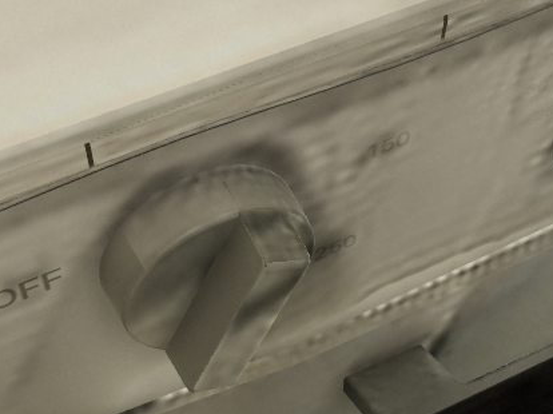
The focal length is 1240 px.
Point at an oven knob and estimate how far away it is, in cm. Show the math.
Pixel: (202, 263)
Endpoints: (140, 343), (287, 185)
Apparent span = sqrt((287 - 140)^2 + (343 - 185)^2) = 216 px
Physical span: about 3.8 cm
Depth = focal length * physical span / apparent span = 1240 * 3.8 / 216 = 21.8 cm
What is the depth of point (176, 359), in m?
0.220
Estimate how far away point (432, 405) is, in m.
0.279
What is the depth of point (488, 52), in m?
0.222
